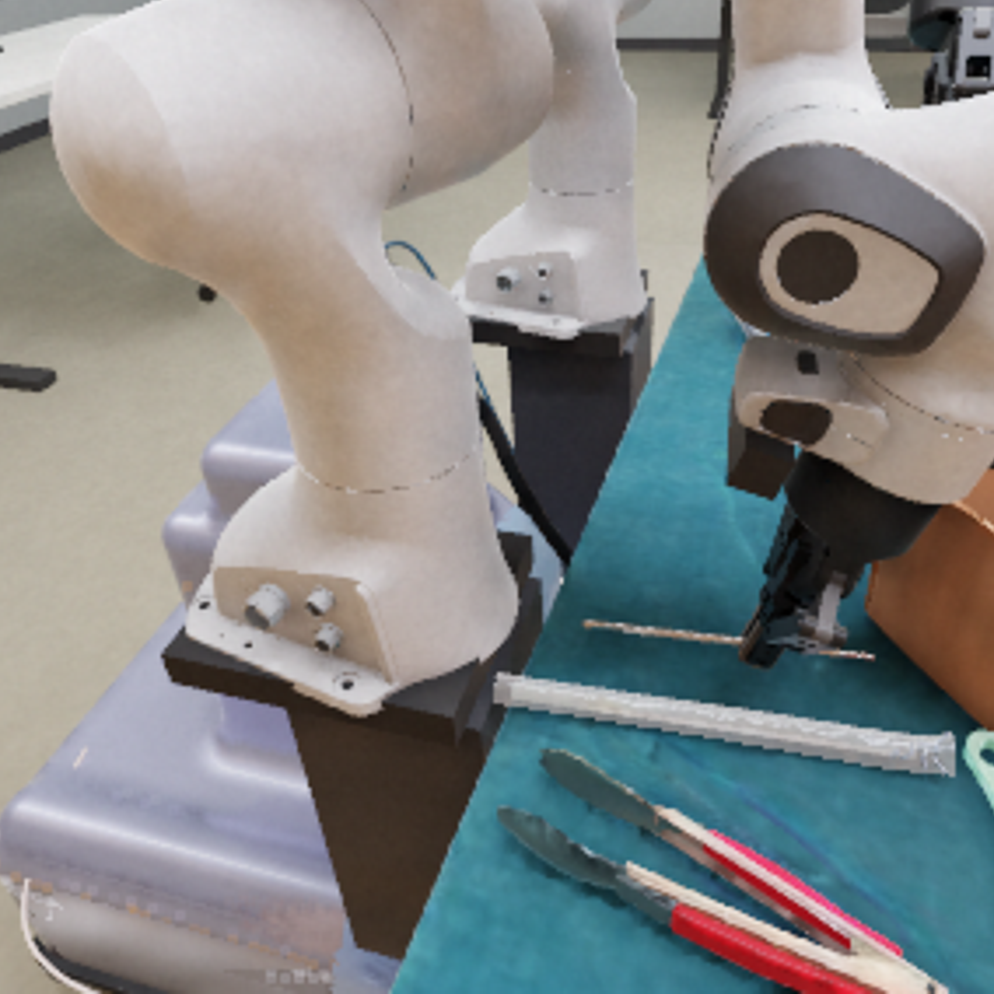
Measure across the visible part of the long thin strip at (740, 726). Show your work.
True span ≈ 27.0 cm
Edge pixels: (493, 694), (955, 755)
Apparent span = √((955 − 493)² + (755 − 694)²) = 466 px
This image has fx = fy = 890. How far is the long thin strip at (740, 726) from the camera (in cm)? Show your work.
Depth = focal length × true span ÷ apparent span = 890 × 27.0 ÷ 466 = 51.6 cm
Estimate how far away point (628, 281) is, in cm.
94.7
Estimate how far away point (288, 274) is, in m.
0.390
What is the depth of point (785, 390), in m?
0.426
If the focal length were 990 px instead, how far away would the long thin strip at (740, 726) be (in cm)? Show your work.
Depth = focal length × true span ÷ apparent span = 990 × 27.0 ÷ 466 = 57.4 cm
